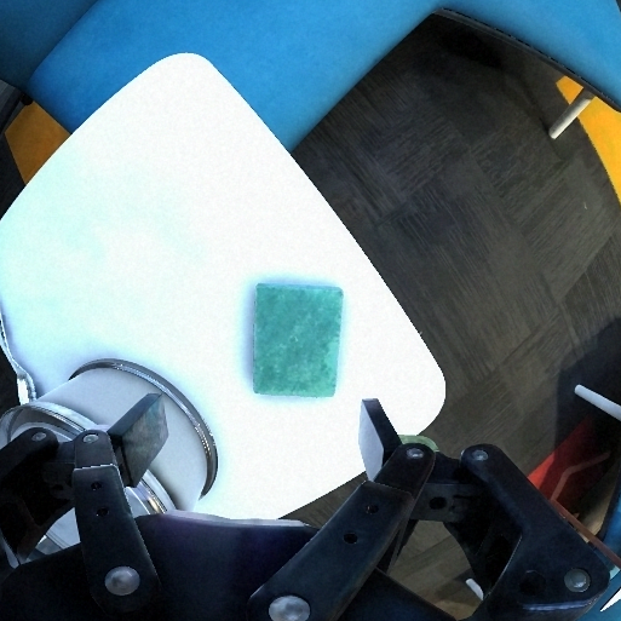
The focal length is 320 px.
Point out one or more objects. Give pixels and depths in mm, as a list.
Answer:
- green sponge (297,340): 224 mm
- silver spoon (28,387): 243 mm

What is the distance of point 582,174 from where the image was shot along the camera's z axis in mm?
822

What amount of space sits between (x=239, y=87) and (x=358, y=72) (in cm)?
19.7

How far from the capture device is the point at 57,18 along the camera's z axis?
0.265m

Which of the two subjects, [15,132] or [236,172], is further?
[15,132]

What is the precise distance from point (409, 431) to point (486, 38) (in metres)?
1.282

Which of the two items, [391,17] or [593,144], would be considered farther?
[593,144]

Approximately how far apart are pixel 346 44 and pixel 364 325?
0.424m

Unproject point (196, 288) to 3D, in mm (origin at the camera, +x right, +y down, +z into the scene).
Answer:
(-86, -16, 234)

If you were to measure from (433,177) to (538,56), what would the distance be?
46.1 cm

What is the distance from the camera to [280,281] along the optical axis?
0.770ft

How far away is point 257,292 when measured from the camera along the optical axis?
8.62 inches

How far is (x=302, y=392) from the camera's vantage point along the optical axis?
0.231 meters

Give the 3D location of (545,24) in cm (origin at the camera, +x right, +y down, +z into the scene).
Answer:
(51.2, -58.2, 35.0)

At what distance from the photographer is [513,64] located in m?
0.749

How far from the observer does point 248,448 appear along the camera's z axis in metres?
0.259

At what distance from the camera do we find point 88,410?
167mm

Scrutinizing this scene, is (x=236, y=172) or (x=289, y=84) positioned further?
(x=289, y=84)
